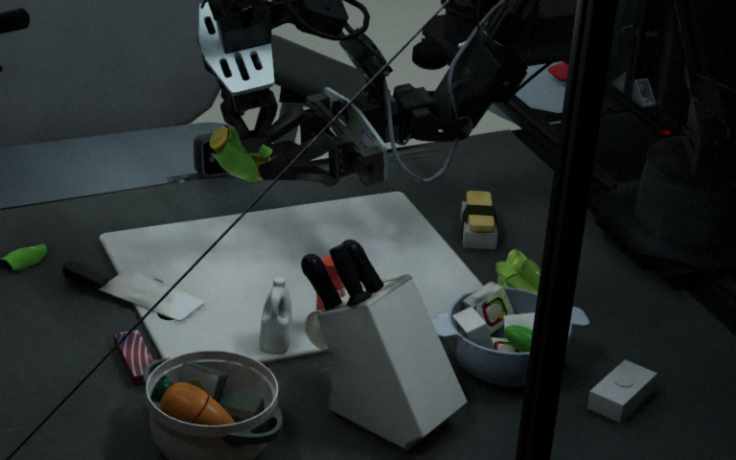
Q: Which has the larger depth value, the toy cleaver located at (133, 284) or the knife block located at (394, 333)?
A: toy cleaver
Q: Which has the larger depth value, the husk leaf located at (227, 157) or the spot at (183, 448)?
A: husk leaf located at (227, 157)
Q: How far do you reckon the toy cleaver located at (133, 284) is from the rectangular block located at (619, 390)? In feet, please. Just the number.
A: 1.7
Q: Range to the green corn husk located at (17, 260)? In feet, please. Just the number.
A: 5.8
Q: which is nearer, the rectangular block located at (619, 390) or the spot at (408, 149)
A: rectangular block located at (619, 390)
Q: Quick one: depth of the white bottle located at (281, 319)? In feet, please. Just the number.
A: 5.4
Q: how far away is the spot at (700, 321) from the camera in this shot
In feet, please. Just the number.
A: 5.8
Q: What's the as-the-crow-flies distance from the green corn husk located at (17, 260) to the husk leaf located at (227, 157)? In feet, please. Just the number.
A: 0.8
